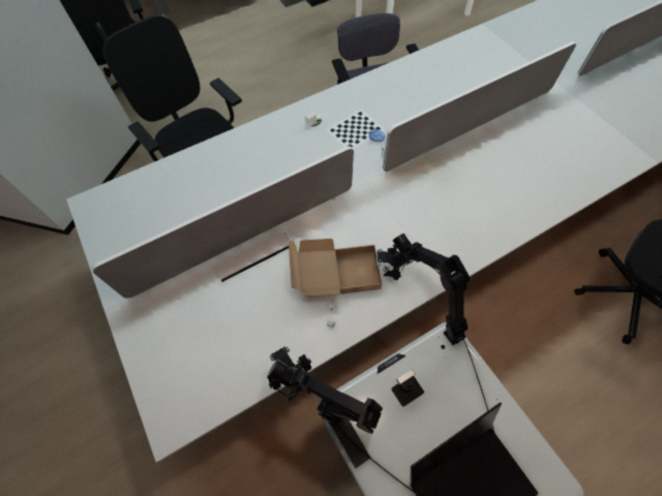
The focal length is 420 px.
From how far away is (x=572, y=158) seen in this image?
2252 millimetres

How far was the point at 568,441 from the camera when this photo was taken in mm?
2259

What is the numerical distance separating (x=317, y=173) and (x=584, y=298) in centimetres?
196.0

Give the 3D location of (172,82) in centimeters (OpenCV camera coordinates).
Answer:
(-99.3, -103.9, 260.9)

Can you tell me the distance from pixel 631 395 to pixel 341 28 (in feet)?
9.345

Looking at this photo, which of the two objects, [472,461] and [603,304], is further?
[603,304]

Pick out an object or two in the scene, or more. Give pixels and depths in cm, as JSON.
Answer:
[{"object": "hatch cover", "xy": [246, 260], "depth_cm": 199.0}, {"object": "brown cardboard box", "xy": [361, 272], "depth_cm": 194.8}]

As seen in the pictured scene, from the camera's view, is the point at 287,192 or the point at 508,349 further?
the point at 508,349

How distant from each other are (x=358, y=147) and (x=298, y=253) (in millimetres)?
778

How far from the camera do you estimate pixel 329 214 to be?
211.0 cm

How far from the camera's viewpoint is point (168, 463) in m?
2.248

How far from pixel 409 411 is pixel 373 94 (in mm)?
1803

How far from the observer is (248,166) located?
227.0 cm

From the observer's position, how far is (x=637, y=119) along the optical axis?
93.73 inches

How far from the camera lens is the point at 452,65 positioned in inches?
103.68

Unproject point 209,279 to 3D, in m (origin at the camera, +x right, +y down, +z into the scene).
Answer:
(-0.568, 0.147, 1.948)

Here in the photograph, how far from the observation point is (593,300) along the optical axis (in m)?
2.646

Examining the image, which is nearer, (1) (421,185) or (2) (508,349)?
(1) (421,185)
